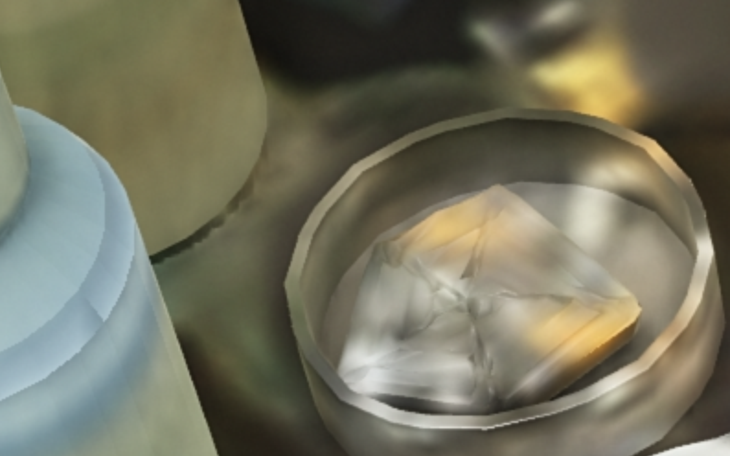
Depth estimate for the pale green bottle at column 45, row 388, please. Measure in cm. Use a full sentence.
From the look of it, the pale green bottle at column 45, row 388 is 67.2 cm from the camera.
Depth estimate for the spot at pixel column 45, row 122, please. Measure in cm. Use a full sentence.
From the look of it, the spot at pixel column 45, row 122 is 69.1 cm from the camera.
Depth estimate for the spot at pixel column 683, row 100, please. Measure in cm. Use a full sentence.
From the look of it, the spot at pixel column 683, row 100 is 82.9 cm from the camera.
